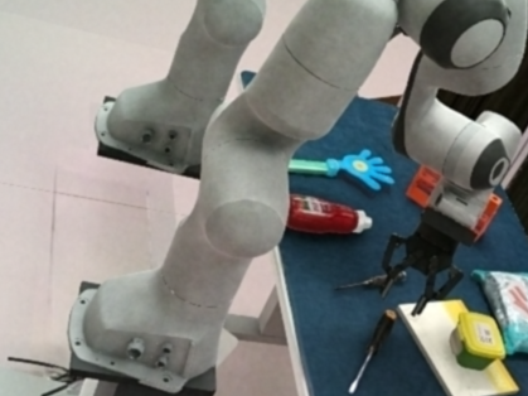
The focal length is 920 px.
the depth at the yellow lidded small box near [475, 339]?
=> 1.55 m
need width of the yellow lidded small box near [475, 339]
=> 0.09 m
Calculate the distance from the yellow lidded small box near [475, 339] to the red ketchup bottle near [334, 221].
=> 0.34 m
